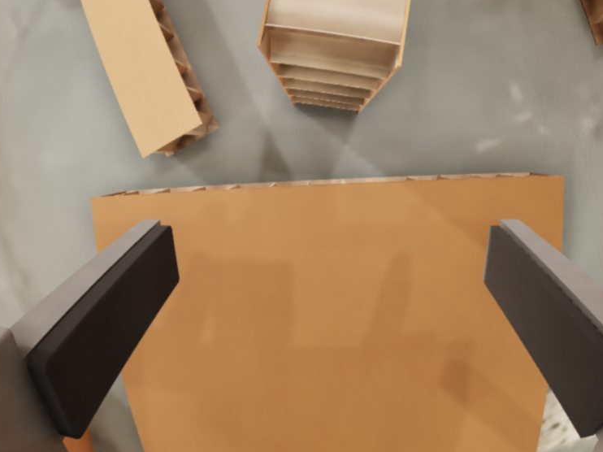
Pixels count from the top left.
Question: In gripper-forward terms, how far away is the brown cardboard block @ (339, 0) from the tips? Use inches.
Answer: The brown cardboard block @ (339, 0): 0.2 in.

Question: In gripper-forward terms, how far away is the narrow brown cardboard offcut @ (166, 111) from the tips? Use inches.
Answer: The narrow brown cardboard offcut @ (166, 111): 2.7 in.

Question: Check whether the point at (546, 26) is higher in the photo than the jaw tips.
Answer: Yes.

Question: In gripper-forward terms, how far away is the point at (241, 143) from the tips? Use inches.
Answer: The point at (241, 143): 3.7 in.

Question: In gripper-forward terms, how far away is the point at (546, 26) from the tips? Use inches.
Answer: The point at (546, 26): 4.3 in.

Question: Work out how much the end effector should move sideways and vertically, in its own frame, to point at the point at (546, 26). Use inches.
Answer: The gripper should go 3.8 in right and 2.3 in up.

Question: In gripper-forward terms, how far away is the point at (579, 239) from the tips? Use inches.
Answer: The point at (579, 239): 3.6 in.

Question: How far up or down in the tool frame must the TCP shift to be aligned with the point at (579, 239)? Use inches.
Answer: The gripper's vertical error to the point at (579, 239), expressed in its own frame, is 1.5 in down.

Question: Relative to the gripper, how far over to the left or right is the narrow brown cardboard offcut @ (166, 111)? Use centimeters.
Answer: Around 5.9 cm left.

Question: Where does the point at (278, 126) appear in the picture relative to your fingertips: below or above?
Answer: In the picture, the point at (278, 126) is above the fingertips.

